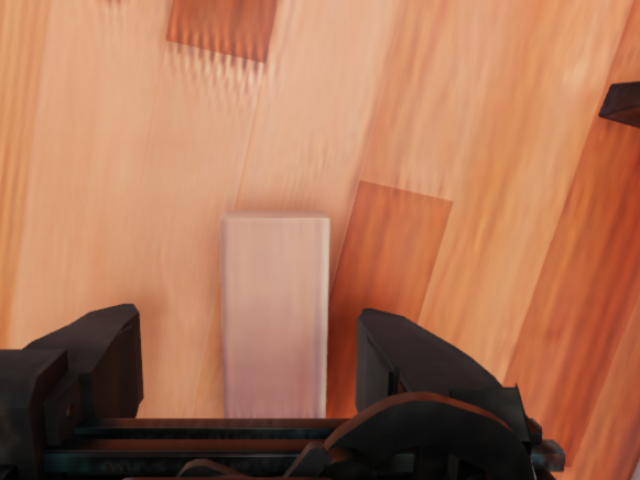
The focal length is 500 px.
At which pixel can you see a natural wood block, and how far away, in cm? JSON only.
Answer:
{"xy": [262, 320], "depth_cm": 13.5}

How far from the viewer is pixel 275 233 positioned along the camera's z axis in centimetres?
13.1

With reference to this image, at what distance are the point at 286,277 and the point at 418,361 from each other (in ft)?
0.17

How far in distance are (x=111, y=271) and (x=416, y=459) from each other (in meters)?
0.10

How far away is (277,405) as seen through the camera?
0.14 metres

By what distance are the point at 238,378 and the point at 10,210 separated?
0.08 metres

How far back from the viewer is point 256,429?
82mm

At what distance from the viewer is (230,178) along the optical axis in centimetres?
14.3

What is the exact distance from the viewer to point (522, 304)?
0.515 feet

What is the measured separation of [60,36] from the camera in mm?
133

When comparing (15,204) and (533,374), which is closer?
(15,204)

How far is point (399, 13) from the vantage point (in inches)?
5.48

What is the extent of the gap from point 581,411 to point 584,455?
0.051 ft

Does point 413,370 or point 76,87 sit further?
point 76,87

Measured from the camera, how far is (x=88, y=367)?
84 mm

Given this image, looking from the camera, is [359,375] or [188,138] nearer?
[359,375]

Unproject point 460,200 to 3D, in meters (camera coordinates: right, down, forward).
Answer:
(0.040, -0.011, 0.150)

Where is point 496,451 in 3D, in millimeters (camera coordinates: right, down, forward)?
(23, 28, 68)
